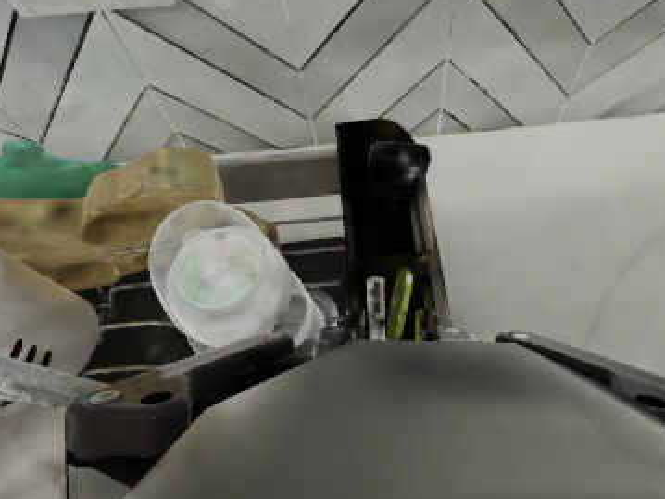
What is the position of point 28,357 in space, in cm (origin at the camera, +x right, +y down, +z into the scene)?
(-19.0, 6.7, 30.1)

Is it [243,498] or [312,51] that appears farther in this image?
[312,51]

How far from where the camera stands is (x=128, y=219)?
289mm

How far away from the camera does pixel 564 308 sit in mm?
374

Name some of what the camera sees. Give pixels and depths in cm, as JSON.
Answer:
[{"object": "straight silver rod", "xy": [375, 282], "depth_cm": 18.0}, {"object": "black utensil", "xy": [401, 167], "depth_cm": 27.5}]

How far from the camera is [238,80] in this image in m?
0.43

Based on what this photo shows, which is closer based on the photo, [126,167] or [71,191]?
[126,167]

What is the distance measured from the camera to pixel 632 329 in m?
0.36

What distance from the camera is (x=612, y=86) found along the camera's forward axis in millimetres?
429

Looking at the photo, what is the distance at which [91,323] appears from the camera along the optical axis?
1.142 feet

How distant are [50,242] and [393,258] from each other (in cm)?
20.1

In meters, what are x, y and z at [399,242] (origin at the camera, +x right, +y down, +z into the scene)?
(0.058, -0.007, 0.345)

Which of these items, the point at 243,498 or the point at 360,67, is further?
the point at 360,67

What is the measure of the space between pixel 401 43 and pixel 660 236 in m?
0.32

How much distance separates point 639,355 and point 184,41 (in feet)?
1.61

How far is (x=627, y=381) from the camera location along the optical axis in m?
0.09

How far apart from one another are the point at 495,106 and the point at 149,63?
36.1cm

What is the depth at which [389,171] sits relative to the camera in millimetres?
279
